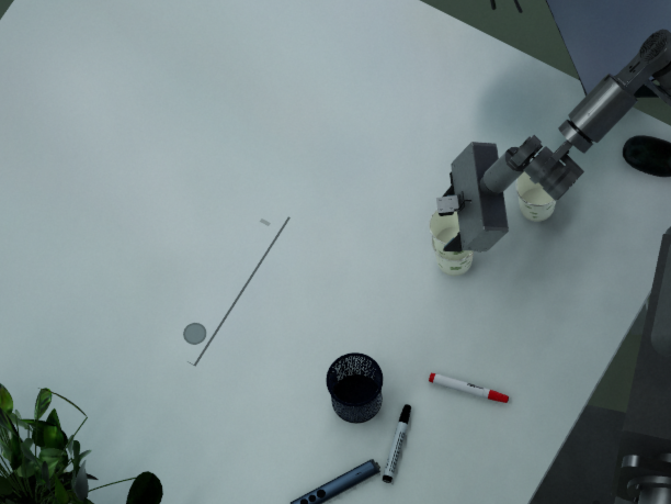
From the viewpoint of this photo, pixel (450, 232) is 4.14m away.
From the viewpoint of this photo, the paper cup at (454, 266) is 4.13m away.
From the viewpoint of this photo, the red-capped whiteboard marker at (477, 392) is 4.09m away.
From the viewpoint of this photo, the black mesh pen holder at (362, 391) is 4.11m away.
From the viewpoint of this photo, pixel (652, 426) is 3.22m away.
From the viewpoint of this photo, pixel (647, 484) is 3.25m away.
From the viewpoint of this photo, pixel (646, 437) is 3.23m away.
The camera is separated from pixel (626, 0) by 4.23m.
